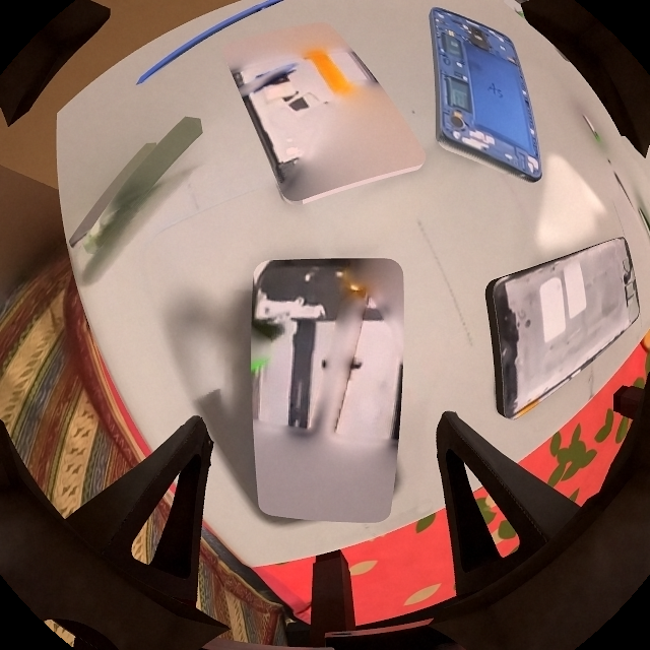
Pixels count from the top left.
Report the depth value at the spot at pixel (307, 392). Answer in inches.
5.2 in

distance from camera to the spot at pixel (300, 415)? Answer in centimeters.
13.1 cm

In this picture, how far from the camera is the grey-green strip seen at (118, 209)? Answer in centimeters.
12.0 cm

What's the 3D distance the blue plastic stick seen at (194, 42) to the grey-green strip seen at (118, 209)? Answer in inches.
6.1 in

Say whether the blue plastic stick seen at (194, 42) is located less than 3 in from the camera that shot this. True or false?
false

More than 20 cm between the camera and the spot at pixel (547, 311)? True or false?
false

